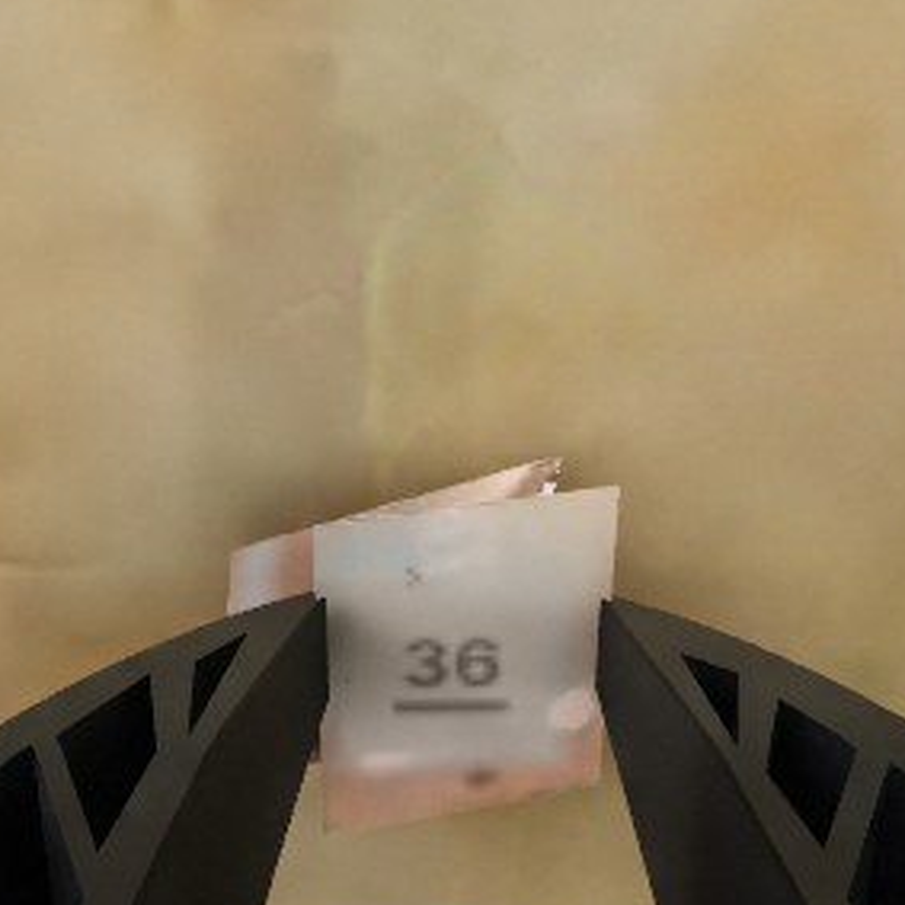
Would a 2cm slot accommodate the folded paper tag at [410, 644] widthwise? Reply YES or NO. NO
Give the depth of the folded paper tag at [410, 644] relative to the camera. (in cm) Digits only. 11.2
